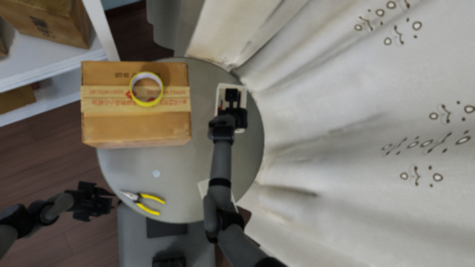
The yellow tape roll near x=139, y=75 measures 8.6 cm across.
From the yellow tape roll near x=139, y=75 to the brown cardboard box near x=105, y=104 it is 11.8 cm.
The depth of the brown cardboard box near x=105, y=104 is 86.2 cm.
